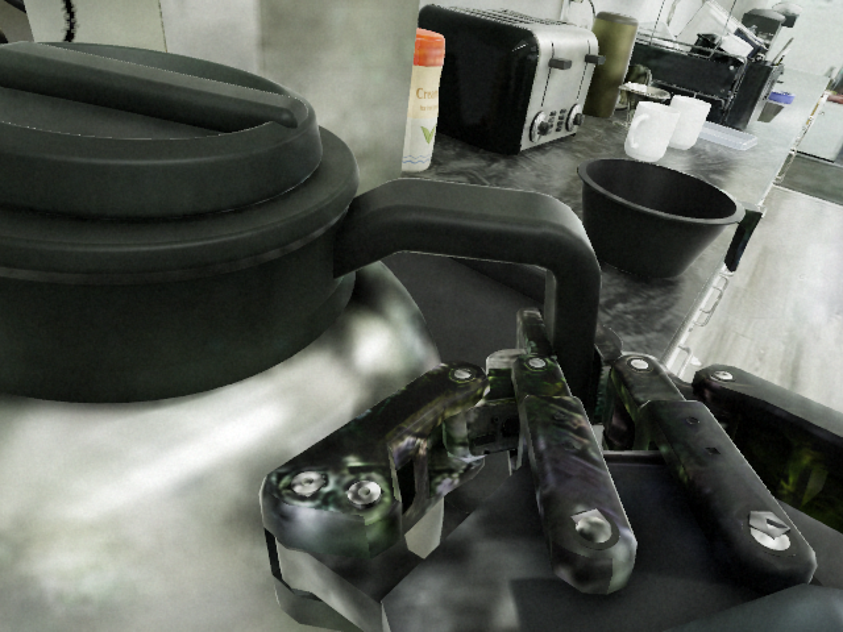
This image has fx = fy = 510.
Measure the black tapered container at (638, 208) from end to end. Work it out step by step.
Actual size ≈ 19.1 cm
Opposite edges: (582, 203), (746, 244)
Apparent size = √((746 − 582)² + (244 − 203)²) = 169 px
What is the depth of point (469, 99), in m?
0.81
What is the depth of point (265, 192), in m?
0.10
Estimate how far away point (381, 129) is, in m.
0.41
